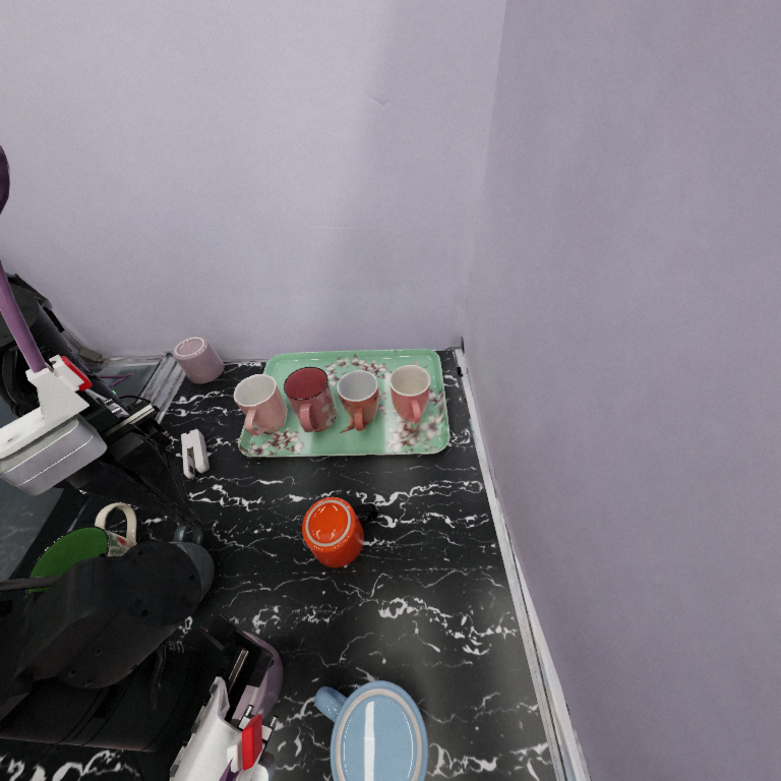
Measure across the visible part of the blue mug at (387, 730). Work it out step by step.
Physical span: about 10.1 cm
Opposite edges: (332, 730), (426, 730)
Span in the image = 426 - 332 = 94 px
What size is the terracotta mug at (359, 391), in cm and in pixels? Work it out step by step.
Physical span: about 11.9 cm
Opposite edges: (352, 371), (370, 423)
Span in the image = sqrt((370 - 352)^2 + (423 - 371)^2) = 55 px
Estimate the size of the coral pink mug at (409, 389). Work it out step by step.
Physical span: about 11.7 cm
Opposite edges: (409, 365), (409, 420)
Span in the image = 420 - 365 = 55 px
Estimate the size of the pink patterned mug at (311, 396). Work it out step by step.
Physical span: about 13.7 cm
Opposite edges: (299, 369), (326, 429)
Span in the image = sqrt((326 - 299)^2 + (429 - 369)^2) = 66 px
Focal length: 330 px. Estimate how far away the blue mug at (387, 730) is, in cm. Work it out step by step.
Depth = focal length * physical span / span in the image = 330 * 10.1 / 94 = 35.5 cm
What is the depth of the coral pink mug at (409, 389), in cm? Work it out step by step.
Depth = focal length * physical span / span in the image = 330 * 11.7 / 55 = 70.2 cm
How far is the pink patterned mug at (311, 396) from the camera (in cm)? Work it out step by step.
Depth = focal length * physical span / span in the image = 330 * 13.7 / 66 = 68.5 cm
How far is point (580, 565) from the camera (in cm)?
34.7
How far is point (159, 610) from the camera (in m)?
0.191
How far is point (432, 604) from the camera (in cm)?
49.3
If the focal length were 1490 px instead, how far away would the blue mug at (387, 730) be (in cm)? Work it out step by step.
Depth = focal length * physical span / span in the image = 1490 * 10.1 / 94 = 160.1 cm
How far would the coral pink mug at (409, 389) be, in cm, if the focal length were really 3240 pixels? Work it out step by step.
Depth = focal length * physical span / span in the image = 3240 * 11.7 / 55 = 689.2 cm
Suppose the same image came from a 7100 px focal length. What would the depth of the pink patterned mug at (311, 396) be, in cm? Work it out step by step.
Depth = focal length * physical span / span in the image = 7100 * 13.7 / 66 = 1473.8 cm
